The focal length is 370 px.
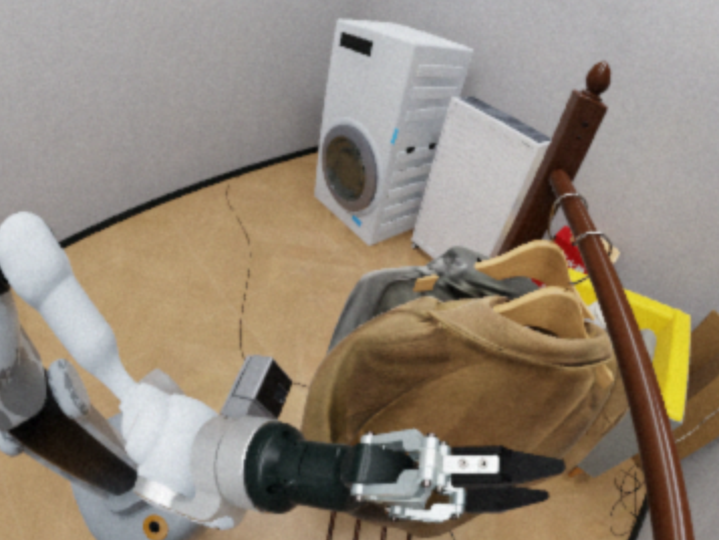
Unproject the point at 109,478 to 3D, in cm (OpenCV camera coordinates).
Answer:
(-75.3, 58.8, 79.7)

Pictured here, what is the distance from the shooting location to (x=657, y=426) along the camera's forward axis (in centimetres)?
15.5

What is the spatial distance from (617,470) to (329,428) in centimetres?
185.5

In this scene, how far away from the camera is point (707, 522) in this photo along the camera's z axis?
0.713 metres

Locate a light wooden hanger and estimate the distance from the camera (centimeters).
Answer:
(556, 309), 34.9 centimeters

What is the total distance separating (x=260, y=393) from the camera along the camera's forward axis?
0.924 ft

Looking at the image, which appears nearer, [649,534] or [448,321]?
[448,321]

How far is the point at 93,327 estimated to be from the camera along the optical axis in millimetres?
486

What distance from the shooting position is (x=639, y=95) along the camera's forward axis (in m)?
1.325

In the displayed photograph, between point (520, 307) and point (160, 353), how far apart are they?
1806mm

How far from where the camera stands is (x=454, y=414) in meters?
0.471

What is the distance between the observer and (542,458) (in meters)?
0.156

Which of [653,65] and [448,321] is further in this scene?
[653,65]

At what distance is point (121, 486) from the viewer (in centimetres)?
87.0

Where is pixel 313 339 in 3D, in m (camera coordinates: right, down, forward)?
(-0.241, 0.354, 1.875)

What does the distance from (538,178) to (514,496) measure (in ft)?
1.224

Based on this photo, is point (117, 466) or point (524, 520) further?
point (524, 520)

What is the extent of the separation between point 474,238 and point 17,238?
79.58 inches

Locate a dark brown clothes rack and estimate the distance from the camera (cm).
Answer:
[665, 526], 11.3 cm
